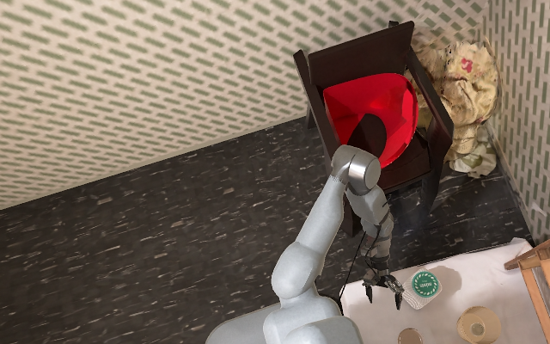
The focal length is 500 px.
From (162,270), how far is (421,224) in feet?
4.27

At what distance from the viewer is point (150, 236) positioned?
102.24 inches

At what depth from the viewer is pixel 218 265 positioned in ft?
8.21

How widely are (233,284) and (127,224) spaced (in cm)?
65.5

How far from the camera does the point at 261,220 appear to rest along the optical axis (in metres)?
2.55

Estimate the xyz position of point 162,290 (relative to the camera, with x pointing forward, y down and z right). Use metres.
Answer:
(2.492, 0.586, -0.556)

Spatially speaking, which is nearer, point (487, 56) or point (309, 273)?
point (309, 273)

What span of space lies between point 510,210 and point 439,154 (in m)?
0.65

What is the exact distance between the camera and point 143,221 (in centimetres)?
263.2

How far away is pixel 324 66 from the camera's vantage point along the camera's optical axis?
1.95 meters

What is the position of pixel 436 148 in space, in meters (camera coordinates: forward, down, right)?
(2.060, -0.097, 0.660)

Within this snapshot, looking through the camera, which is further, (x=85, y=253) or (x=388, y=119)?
(x=85, y=253)

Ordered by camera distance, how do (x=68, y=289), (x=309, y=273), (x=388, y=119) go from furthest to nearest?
1. (x=68, y=289)
2. (x=388, y=119)
3. (x=309, y=273)

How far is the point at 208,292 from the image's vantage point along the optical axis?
8.070 ft

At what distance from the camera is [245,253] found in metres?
2.50

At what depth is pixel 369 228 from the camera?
1611mm

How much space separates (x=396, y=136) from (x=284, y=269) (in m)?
1.01
